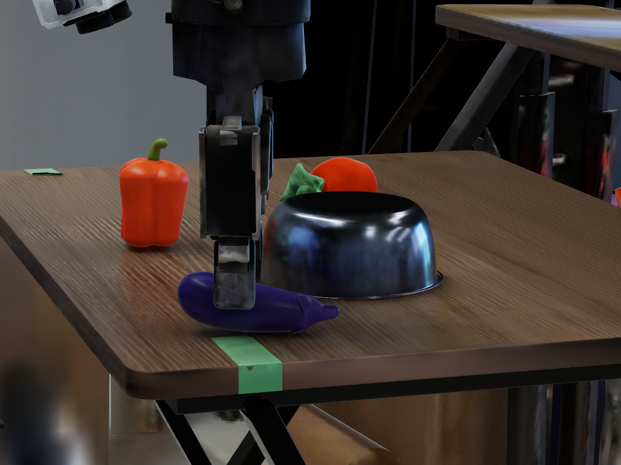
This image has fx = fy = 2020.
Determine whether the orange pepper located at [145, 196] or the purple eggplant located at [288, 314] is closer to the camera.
purple eggplant
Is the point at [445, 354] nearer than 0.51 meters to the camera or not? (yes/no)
no
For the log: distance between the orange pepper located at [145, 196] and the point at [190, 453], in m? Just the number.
0.43
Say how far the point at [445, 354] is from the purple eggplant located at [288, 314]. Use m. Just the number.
0.09
